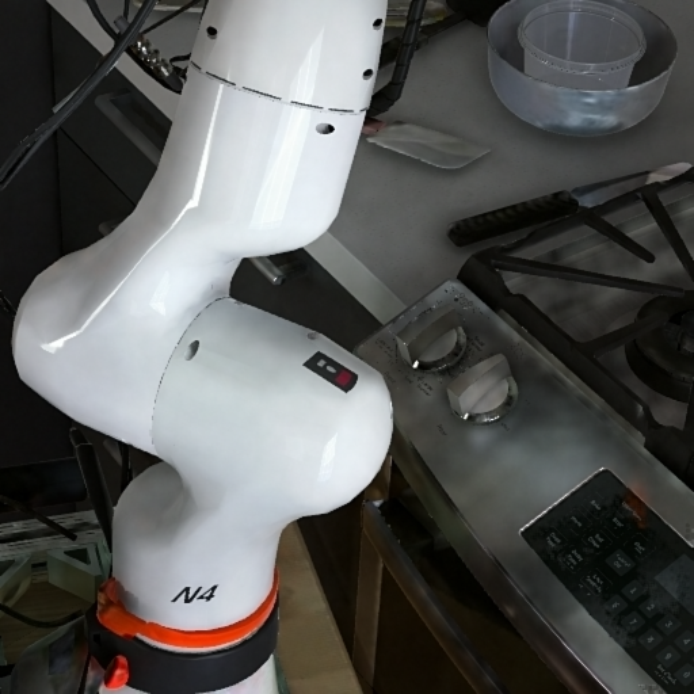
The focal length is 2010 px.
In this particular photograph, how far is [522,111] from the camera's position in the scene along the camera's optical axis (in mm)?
1840

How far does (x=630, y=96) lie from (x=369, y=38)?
0.69 m

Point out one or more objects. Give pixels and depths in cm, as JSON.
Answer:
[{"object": "range knob", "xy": [475, 403], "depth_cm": 153.7}]

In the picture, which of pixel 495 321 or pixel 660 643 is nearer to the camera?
pixel 660 643

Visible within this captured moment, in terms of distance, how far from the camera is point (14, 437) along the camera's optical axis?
8.104 feet

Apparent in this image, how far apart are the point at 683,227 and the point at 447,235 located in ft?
0.69

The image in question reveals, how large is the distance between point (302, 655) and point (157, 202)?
1.739 ft

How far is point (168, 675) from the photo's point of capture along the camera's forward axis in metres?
1.35

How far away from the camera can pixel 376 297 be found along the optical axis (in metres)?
1.70

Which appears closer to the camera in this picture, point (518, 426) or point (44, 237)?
point (518, 426)

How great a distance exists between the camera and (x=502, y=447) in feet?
4.99

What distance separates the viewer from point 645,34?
6.284 feet

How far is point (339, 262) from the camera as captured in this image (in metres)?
1.73

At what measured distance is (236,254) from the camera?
1.21 m

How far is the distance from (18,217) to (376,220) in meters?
0.66

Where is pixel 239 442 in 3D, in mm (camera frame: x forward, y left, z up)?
(1192, 64, -57)

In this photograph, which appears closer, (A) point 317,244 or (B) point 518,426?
(B) point 518,426

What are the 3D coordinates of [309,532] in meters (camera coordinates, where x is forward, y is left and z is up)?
(2.001, 0.037, -0.184)
